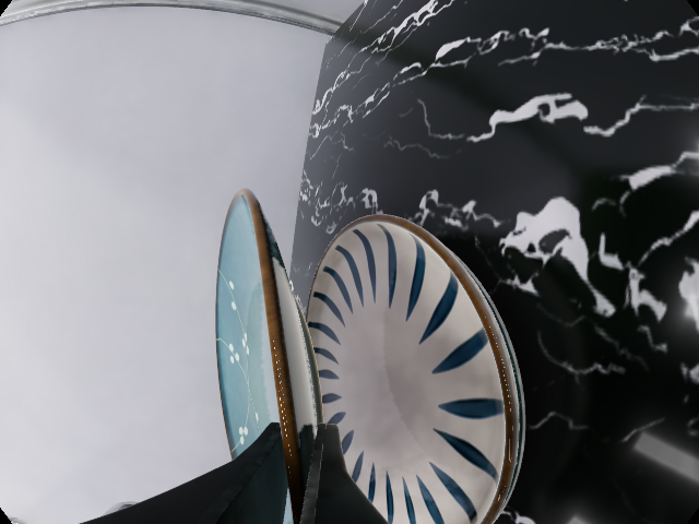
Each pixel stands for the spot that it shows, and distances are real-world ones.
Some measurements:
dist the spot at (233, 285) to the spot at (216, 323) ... 5.1 centimetres
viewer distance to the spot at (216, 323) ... 23.4 centimetres
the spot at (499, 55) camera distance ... 11.2 centimetres
